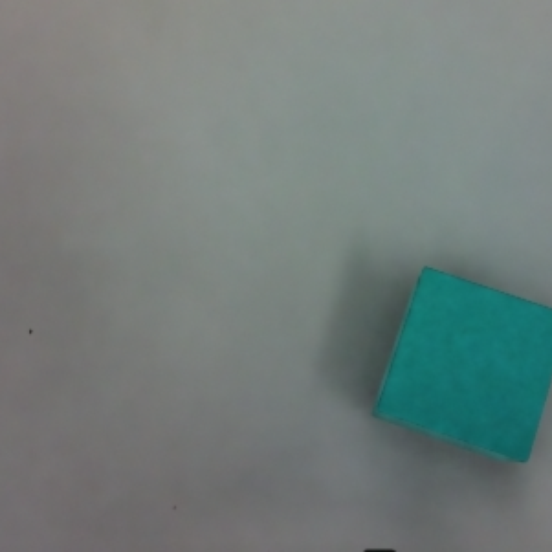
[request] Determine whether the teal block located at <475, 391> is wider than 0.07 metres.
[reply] No.
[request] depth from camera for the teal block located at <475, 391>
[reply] 0.224 metres from the camera.
